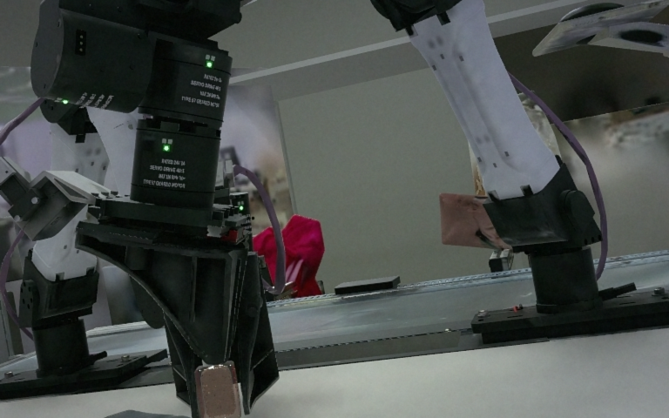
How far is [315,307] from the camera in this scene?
48.73 inches

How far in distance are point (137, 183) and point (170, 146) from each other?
0.04 meters

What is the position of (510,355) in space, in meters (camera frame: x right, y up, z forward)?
(0.162, -0.135, 0.685)

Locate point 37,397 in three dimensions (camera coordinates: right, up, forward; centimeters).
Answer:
(-35.8, -22.7, 90.0)

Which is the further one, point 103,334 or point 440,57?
point 103,334

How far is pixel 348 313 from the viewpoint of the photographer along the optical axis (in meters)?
1.11

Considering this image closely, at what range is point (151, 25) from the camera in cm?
48.2

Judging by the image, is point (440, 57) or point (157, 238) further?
point (440, 57)

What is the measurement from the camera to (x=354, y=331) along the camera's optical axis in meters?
0.96

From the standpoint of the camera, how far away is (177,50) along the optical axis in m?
0.48

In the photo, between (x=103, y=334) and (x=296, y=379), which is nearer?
(x=296, y=379)

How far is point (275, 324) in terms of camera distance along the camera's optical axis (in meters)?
1.13

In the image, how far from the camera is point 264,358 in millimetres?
574

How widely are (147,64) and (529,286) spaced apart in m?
0.76

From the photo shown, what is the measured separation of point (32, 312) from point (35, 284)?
3.3cm

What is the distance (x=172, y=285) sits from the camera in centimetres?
49.2

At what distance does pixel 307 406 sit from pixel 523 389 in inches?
7.13
